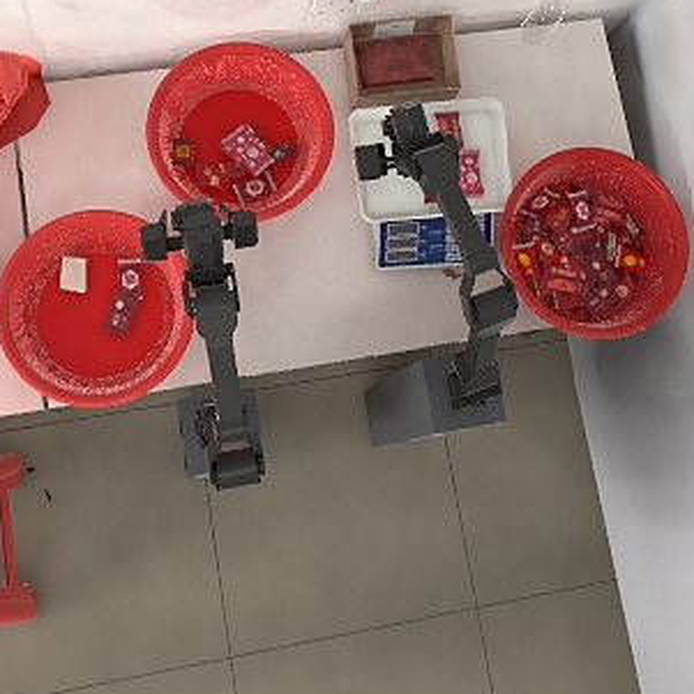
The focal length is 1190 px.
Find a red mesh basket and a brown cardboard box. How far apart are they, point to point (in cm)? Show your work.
Red mesh basket: pixel (58, 344), depth ~ 216.5 cm
Brown cardboard box: pixel (443, 58), depth ~ 241.0 cm
Offset in the image plane ~ 90.0 cm
Depth offset = 241.0 - 216.5 = 24.5 cm
Distance = sqrt(offset in the image plane**2 + depth offset**2) = sqrt(90.0**2 + 24.5**2) = 93.3 cm
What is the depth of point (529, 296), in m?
2.194
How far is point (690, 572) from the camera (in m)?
2.511
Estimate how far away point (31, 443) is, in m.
2.845
